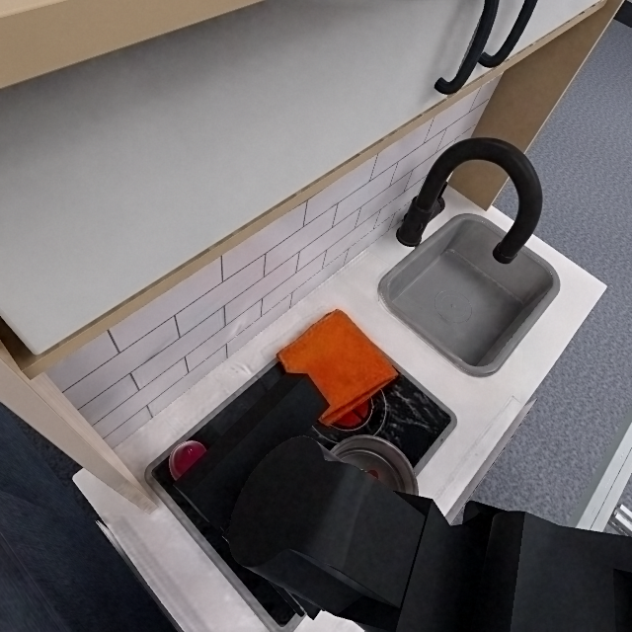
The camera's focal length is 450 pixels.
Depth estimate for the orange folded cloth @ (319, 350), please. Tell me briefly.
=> Around 0.515 m.
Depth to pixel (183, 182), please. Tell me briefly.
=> Somewhere near 0.172 m.
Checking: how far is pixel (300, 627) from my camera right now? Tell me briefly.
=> I'd estimate 0.387 m.
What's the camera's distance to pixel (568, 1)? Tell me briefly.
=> It's roughly 0.366 m from the lens.
